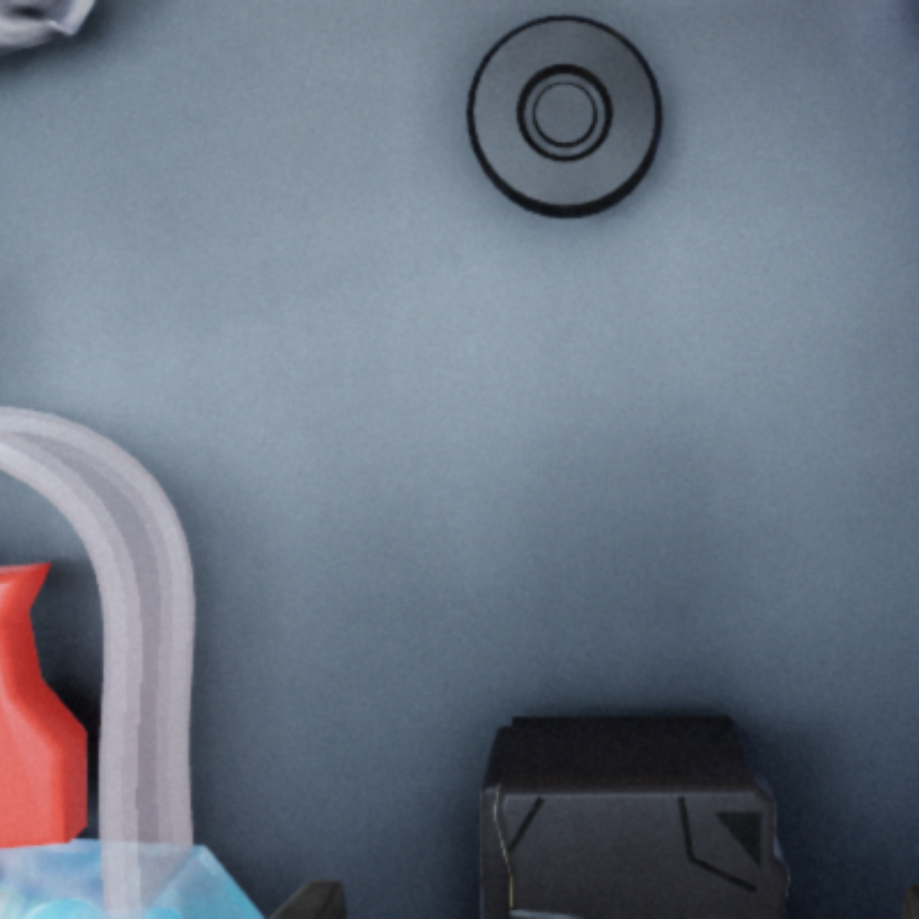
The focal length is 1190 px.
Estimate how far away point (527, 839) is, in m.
0.110
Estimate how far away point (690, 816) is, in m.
0.111
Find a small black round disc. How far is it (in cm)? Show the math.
Position in the image: (561, 113)
Endpoints: (565, 16), (565, 218)
Apparent size = 218 - 16 = 202 px
Actual size ~ 2.0 cm
Distance from the camera = focal length * actual size / apparent size = 1190 * 2.0 / 202 = 11.8 cm
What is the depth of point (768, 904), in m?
0.112
